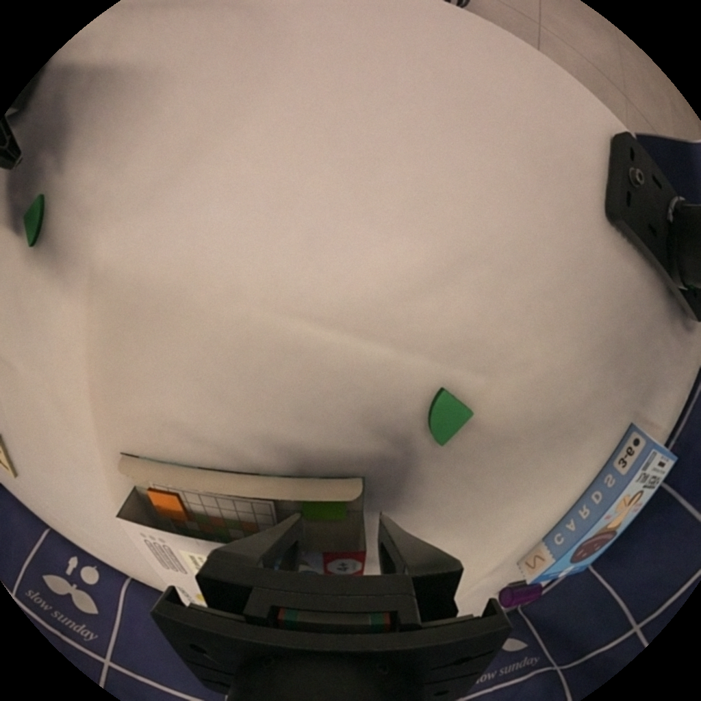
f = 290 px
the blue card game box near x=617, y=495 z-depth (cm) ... 15
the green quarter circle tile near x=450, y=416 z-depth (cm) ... 14
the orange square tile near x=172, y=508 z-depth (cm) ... 15
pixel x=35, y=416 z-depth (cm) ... 13
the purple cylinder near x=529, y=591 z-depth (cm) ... 22
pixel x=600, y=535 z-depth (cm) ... 17
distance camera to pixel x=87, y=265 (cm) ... 11
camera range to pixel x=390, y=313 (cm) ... 13
